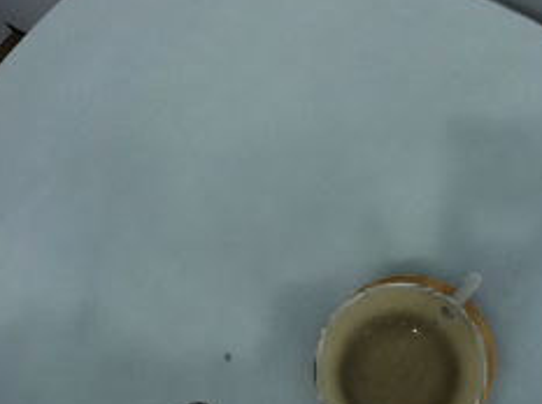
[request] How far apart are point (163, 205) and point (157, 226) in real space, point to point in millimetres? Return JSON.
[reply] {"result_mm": 12}
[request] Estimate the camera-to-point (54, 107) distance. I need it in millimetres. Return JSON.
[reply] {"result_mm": 299}
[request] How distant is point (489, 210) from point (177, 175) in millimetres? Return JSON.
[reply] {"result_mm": 164}
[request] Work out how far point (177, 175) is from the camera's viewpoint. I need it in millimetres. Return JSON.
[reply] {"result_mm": 230}
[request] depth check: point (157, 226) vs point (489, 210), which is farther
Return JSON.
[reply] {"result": "point (157, 226)"}
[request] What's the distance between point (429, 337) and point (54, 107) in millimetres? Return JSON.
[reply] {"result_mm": 310}
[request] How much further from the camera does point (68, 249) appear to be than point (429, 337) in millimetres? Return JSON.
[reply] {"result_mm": 87}
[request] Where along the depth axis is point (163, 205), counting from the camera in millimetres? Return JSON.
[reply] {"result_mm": 224}
